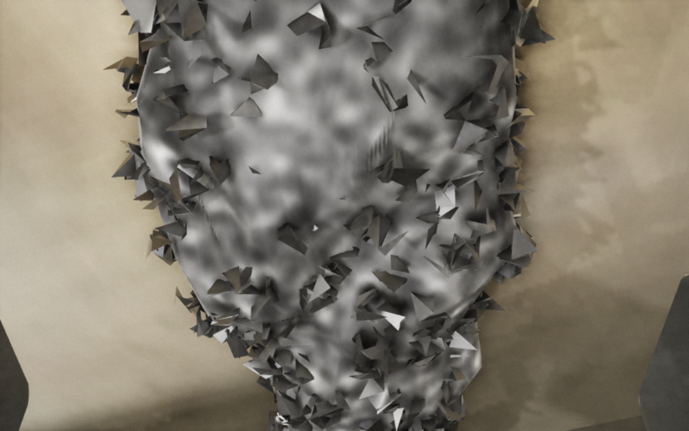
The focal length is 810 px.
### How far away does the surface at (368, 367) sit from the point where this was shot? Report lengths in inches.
5.0 inches

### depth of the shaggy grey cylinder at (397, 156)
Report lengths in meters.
0.103 meters

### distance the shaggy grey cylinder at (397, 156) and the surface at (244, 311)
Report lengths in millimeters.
38 millimeters

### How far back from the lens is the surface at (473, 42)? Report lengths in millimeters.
96 millimeters

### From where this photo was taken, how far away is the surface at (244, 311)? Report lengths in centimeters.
12.4 centimeters

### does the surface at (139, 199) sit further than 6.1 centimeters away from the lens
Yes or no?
yes

